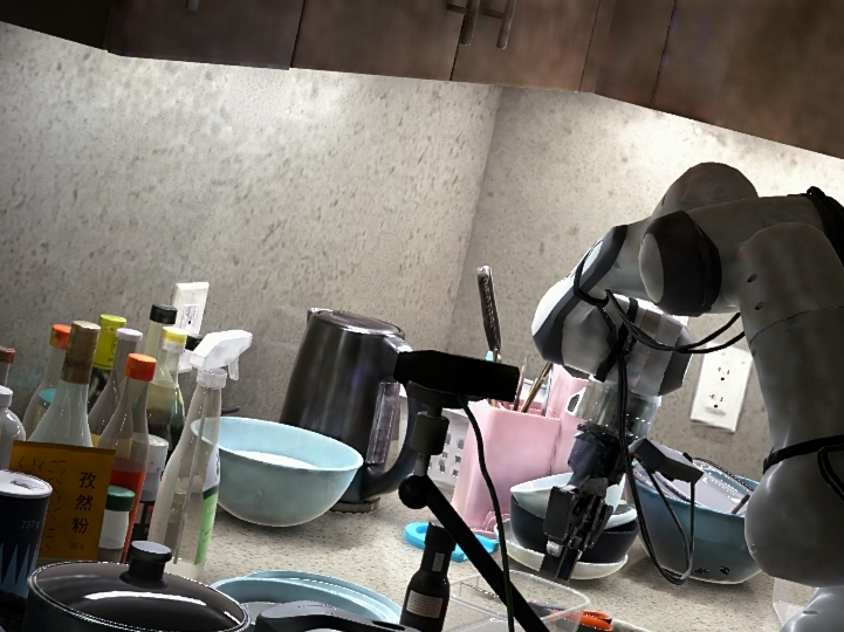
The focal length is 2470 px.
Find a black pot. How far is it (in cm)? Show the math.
Location: (116, 590)
Edge pixels: (32, 570), (242, 605)
Size in the image = √((242 - 32)² + (605 - 570)²) = 213 px
Physical size ≈ 18.4 cm
Depth = focal length · physical size / size in the image = 2470 · 18.4 / 213 = 213.4 cm
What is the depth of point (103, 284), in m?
2.91
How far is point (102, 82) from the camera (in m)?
2.80
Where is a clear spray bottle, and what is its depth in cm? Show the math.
Location: (191, 499)
Edge pixels: (162, 475), (218, 486)
Size in the image = √((218 - 162)² + (486 - 475)²) = 57 px
Physical size ≈ 6.3 cm
Depth = focal length · physical size / size in the image = 2470 · 6.3 / 57 = 273.0 cm
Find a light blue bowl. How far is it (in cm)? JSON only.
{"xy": [270, 497], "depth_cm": 298.5}
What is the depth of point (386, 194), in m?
3.46
